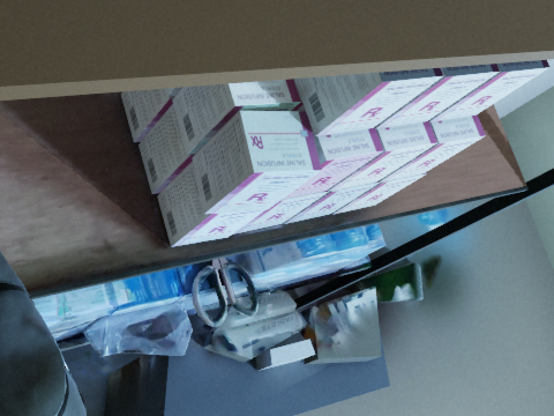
> What's the distance to the surface at (196, 41) from the camera position (cm)?
40.5cm.
> Compute the depth of the surface at (210, 253) in camera coordinates. Use cm.
92.4cm.
> distance the surface at (539, 4) and the surface at (210, 253)
Use cm.
48.8cm.
> The surface at (539, 4) or the surface at (312, 247): which one is nearer the camera?
The surface at (539, 4).
> Give the depth of the surface at (157, 249) relative to the camera. Use cm.
89.3cm.
> what depth is the surface at (0, 79) at
Use cm.
34.6cm.
> What's the depth of the surface at (163, 413) in this frame (cm)?
126.5cm.
